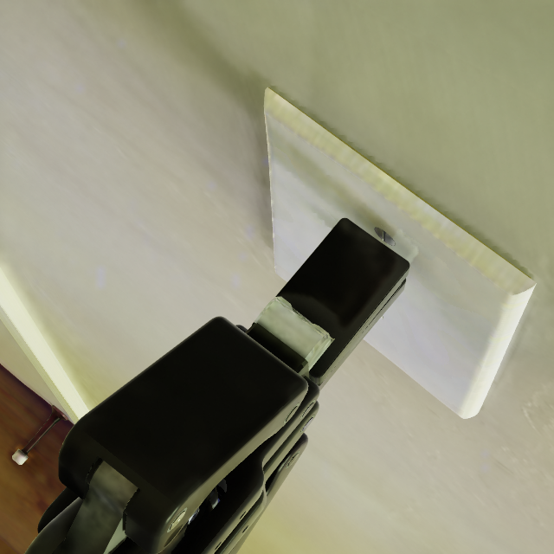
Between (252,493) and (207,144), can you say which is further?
(207,144)

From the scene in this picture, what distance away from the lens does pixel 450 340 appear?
39.0cm

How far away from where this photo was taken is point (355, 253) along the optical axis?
355 millimetres

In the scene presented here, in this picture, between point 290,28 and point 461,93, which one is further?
point 290,28

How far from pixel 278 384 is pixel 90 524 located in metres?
0.052

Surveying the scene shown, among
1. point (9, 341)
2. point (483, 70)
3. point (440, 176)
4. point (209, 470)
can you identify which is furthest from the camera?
point (9, 341)

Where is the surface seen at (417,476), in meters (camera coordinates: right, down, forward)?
(0.058, 0.082, 0.586)

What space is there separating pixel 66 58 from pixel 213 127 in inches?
2.82

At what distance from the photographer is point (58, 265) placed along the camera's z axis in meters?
0.787

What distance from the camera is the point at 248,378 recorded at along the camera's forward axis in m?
0.315

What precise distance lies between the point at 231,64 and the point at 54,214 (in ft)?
1.099

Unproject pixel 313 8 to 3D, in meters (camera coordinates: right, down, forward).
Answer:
(0.008, -0.055, 0.293)

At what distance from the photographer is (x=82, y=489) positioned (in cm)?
29.3

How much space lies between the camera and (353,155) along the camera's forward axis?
33.8 centimetres

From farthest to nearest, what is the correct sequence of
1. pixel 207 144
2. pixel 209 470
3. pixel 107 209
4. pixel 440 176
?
pixel 107 209, pixel 207 144, pixel 440 176, pixel 209 470

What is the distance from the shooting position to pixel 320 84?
1.058 ft

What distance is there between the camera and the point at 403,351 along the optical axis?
0.430 metres

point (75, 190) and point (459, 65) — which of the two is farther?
point (75, 190)

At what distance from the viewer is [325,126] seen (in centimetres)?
34.1

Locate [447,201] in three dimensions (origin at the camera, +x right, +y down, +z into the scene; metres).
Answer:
(0.039, -0.017, 0.327)

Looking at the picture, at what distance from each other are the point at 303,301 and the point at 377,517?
1.308ft

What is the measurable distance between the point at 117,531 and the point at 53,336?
2.601ft

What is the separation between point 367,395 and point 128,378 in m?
0.460
